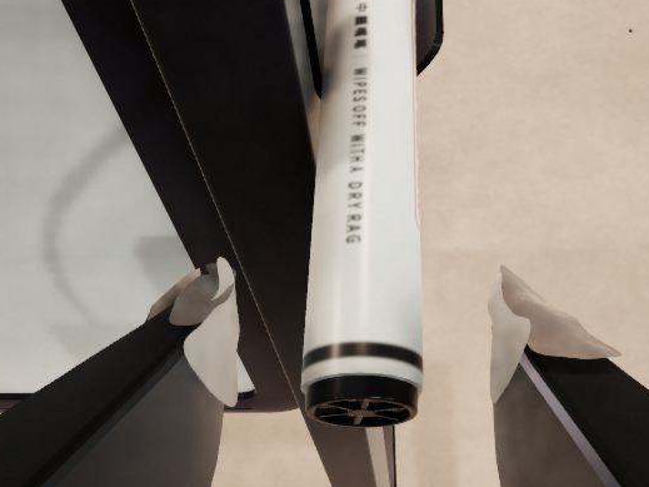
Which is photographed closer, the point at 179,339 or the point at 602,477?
the point at 602,477

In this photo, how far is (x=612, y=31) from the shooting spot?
1.222 metres

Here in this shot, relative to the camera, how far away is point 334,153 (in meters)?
0.112

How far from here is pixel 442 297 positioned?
1.023 meters

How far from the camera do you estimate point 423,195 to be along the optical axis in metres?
1.103

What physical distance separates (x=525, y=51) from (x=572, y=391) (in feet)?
4.002

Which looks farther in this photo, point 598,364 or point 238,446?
point 238,446

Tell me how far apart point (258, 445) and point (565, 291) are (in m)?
0.425

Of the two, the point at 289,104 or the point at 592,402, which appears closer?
the point at 592,402

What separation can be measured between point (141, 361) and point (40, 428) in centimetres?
1.4

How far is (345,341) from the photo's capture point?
0.098 metres

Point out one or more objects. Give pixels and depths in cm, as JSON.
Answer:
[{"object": "whiteboard pen", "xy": [367, 331], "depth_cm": 9.8}]

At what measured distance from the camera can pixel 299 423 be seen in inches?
37.88

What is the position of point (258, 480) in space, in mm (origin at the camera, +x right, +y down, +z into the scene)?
(-73, 267, 935)

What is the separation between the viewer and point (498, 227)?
1066 millimetres

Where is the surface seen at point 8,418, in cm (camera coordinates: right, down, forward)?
(-2.8, 1.5, 7.5)

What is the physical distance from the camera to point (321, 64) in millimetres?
129
